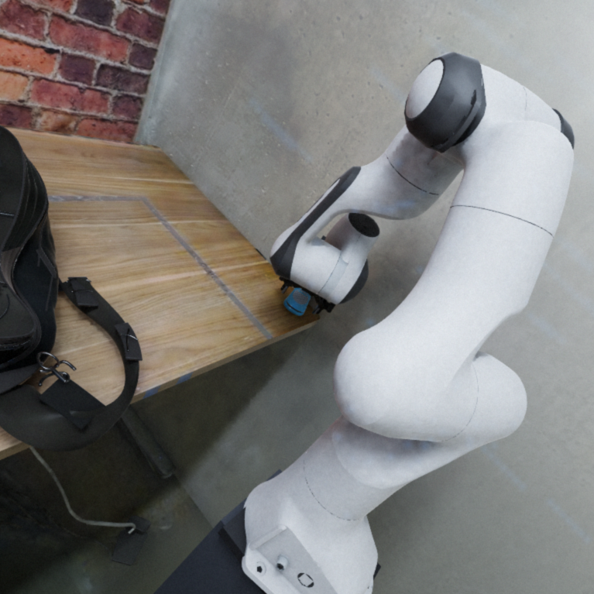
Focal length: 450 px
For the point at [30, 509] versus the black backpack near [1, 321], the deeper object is the point at [30, 509].
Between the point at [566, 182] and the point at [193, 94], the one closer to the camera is the point at [566, 182].
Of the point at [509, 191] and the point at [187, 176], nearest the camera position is the point at [509, 191].
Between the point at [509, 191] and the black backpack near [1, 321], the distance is twenty-two inches.
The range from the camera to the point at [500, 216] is sixteen inches.
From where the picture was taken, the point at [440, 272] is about eighteen inches away.
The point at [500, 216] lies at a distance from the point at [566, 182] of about three inches.
